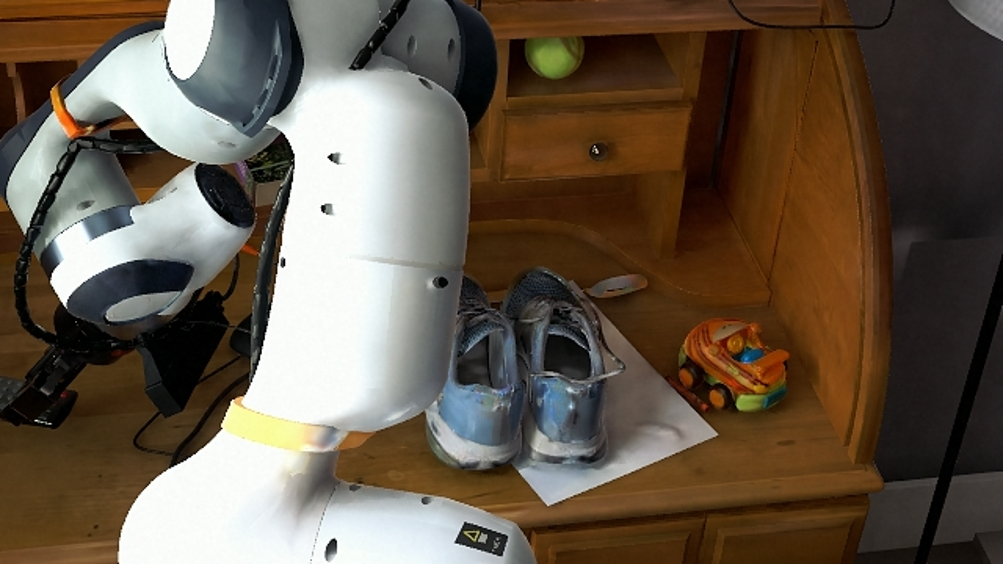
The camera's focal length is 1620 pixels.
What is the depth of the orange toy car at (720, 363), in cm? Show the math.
Actual size ≈ 11.7 cm
Opposite edges: (678, 361), (788, 368)
Size in the image = √((788 - 678)² + (368 - 361)²) = 110 px
Distance from the camera = focal length · actual size / size in the image = 1620 · 11.7 / 110 = 172.3 cm
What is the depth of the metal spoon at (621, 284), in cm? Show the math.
Actual size ≈ 7.5 cm
Opposite edges: (584, 292), (647, 280)
Size in the image = √((647 - 584)² + (292 - 280)²) = 64 px
Distance from the camera = focal length · actual size / size in the image = 1620 · 7.5 / 64 = 189.8 cm
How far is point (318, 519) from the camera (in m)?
0.94
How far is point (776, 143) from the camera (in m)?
1.79
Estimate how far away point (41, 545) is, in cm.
149.2
